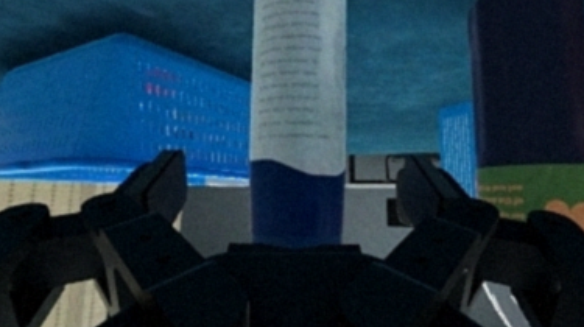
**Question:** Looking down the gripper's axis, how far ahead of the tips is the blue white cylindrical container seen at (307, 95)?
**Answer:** 1.2 in

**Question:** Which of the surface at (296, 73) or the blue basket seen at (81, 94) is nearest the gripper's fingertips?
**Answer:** the surface at (296, 73)

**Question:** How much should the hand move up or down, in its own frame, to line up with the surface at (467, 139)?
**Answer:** down by 3.9 in

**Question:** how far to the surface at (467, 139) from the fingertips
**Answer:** 15.0 in

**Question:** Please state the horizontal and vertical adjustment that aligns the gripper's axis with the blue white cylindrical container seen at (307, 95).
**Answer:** right by 0.2 in, up by 0.9 in

